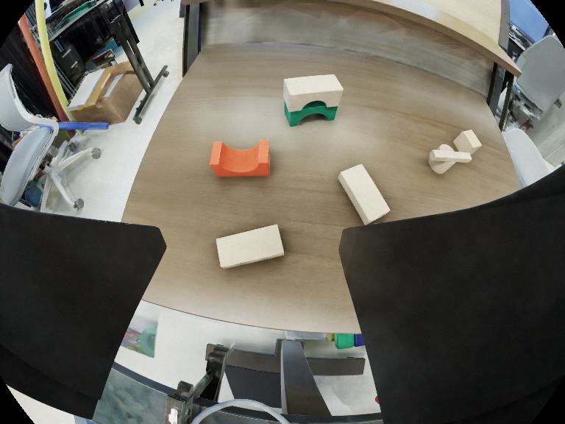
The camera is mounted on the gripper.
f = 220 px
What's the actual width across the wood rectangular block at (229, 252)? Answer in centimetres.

About 2.9 cm.

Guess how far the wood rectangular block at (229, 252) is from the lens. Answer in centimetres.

About 20.0 cm.

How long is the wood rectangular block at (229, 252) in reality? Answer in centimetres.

About 5.9 cm.

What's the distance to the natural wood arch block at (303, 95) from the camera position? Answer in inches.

About 8.4 in.

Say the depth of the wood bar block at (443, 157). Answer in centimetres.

About 21.0 cm.

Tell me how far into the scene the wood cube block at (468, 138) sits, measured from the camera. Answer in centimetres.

About 23.7 cm.

